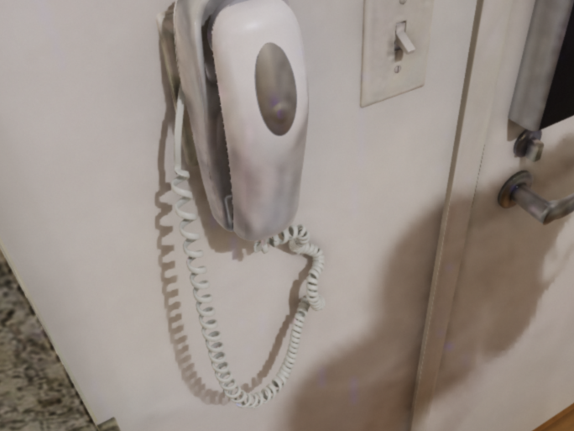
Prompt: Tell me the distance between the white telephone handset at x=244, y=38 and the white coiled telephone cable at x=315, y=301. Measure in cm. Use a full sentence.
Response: Measured in 3D, the distance from the white telephone handset at x=244, y=38 to the white coiled telephone cable at x=315, y=301 is 31.2 centimetres.

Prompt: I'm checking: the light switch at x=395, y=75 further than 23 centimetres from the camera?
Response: yes

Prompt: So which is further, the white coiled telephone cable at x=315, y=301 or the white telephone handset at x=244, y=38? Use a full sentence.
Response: Between the white coiled telephone cable at x=315, y=301 and the white telephone handset at x=244, y=38, the greater distance from the camera belongs to the white coiled telephone cable.

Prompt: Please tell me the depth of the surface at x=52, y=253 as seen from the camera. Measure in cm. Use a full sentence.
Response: The surface at x=52, y=253 lies at roughly 47.0 centimetres from the camera.

